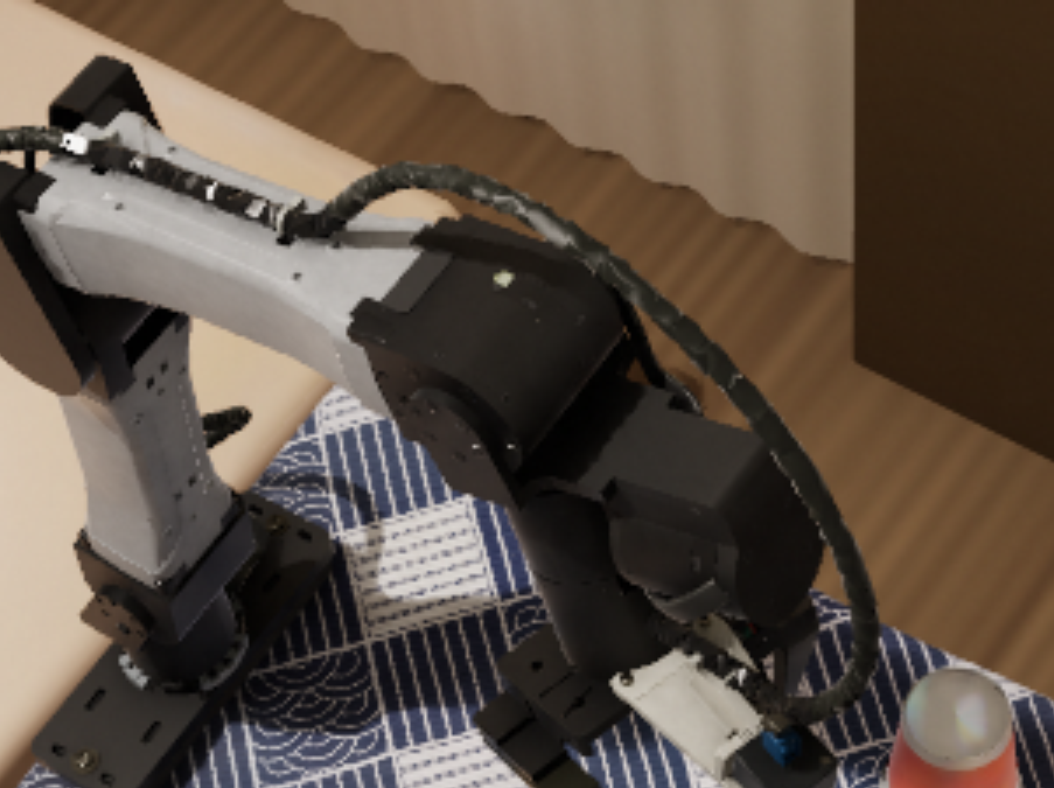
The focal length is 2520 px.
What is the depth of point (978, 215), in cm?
211.9
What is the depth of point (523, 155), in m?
2.60
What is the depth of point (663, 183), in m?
2.56
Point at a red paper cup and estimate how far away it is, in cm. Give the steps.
Position in the image: (940, 758)
Edges: (886, 761), (1014, 761)
Size in pixels = 1014 - 886 = 128 px
True size ~ 6.7 cm
Distance = focal length * true size / size in pixels = 2520 * 6.7 / 128 = 131.9 cm
